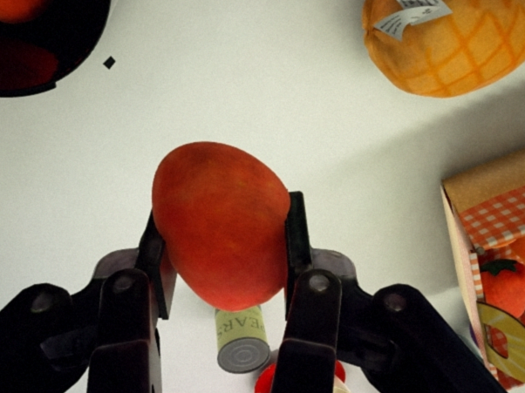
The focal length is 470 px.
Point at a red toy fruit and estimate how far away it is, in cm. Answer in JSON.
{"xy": [235, 224], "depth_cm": 13.3}
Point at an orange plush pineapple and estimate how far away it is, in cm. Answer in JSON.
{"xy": [480, 9], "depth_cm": 23.8}
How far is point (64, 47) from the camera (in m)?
0.251
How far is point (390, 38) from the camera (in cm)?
25.8
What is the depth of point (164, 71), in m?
0.311
